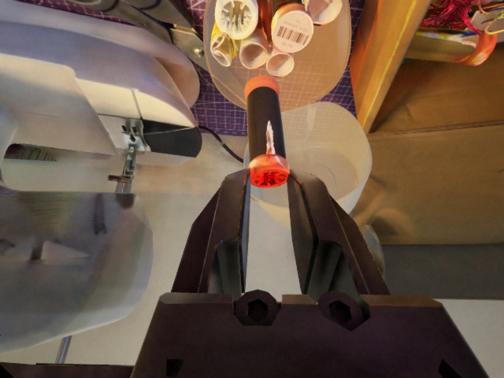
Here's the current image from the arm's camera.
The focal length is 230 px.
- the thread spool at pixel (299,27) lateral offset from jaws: right by 1.2 cm
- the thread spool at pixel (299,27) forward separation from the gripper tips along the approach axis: 3.3 cm
